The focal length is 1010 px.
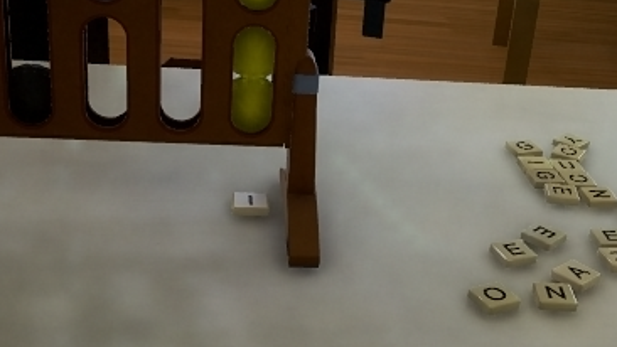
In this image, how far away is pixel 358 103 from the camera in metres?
0.706

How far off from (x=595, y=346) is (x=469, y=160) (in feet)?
0.661

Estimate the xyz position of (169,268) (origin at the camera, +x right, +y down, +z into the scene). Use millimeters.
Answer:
(-66, 46, 492)

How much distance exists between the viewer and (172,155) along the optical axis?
0.607 meters

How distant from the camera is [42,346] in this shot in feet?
1.414

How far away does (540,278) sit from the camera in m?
0.504

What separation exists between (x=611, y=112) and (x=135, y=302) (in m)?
0.415

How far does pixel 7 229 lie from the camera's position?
516 millimetres

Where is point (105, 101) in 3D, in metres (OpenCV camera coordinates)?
(-0.131, -0.046, 0.675)

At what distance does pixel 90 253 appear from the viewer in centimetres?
50.1

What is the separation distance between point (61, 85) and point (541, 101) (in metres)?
0.379

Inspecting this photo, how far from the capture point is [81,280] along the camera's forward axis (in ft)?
1.569

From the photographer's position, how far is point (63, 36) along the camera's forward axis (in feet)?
1.588

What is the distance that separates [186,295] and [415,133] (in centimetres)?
24.5
